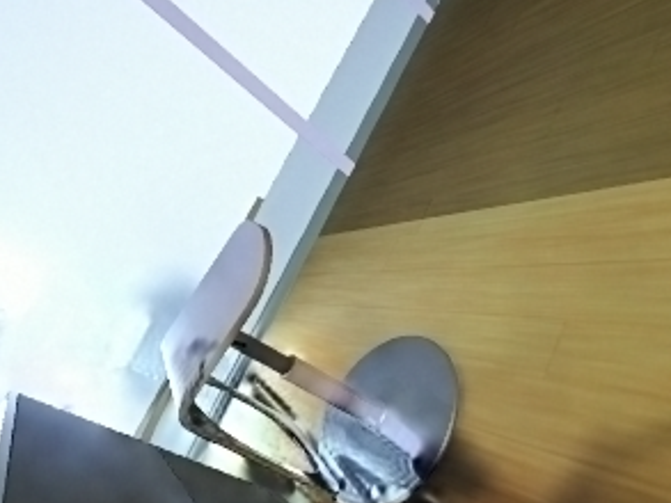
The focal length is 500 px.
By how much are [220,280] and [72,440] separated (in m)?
0.44

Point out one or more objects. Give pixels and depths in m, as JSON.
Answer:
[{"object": "bar stool", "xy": [381, 469], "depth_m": 1.149}]

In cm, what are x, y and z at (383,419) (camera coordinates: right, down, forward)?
(12.3, 44.2, 122.4)

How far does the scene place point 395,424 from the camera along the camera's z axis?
47.08 inches

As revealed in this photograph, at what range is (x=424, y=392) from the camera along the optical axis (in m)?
1.20

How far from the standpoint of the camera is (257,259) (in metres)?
0.94

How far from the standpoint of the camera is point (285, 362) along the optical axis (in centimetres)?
112.1

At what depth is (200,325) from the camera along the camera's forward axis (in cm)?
100.7

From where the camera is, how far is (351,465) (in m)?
1.23

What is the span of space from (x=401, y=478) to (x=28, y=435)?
2.542 feet

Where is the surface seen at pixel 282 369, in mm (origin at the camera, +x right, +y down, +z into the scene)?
(-123, 283, 1120)

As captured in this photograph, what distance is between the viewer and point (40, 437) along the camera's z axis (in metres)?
0.87

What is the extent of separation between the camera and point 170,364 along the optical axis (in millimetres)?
1020
